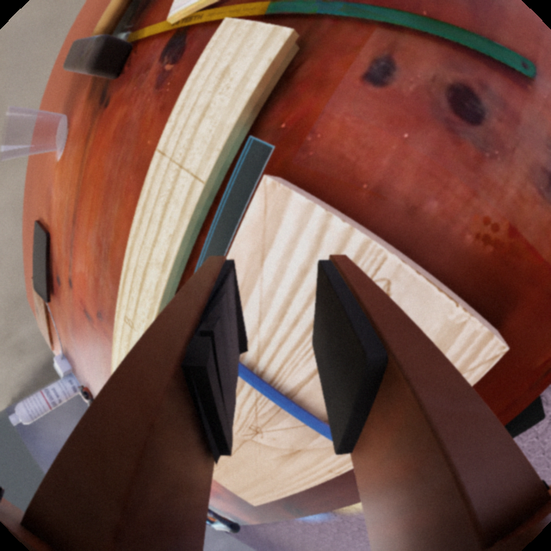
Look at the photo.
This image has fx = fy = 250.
<question>how far r the fingers from the clear plastic cup
I need it in inches. Roughly is fine. Just the number.</question>
<answer>14</answer>
<question>Looking at the image, is the long pale wooden slat @ (192,143) situated on the gripper's left or right?</question>
<answer>left</answer>
<question>How far off are the gripper fingertips from the long slat @ (193,239) in inches? Roughly is fine. Just the number.</question>
<answer>4</answer>
<question>Quick one: gripper-relative move to the spot at pixel (246,411), all three components in inches? Roughly is fine.</question>
<answer>left: 1 / down: 5 / forward: 2</answer>
<question>Estimate the sideways and vertical offset of the sledge hammer from the gripper's line of sight. I need it in inches. Roughly is fine.</question>
<answer>left: 6 / up: 6</answer>
<question>What is the projected distance from the fingertips to the spot at pixel (338,14) along the approach direction in inches? Roughly is fine. Just the number.</question>
<answer>3</answer>
<question>How much should the hand move up or down, in its own frame, to line up with the long pale wooden slat @ (192,143) in inches? Roughly is fine.</question>
<answer>up: 2</answer>
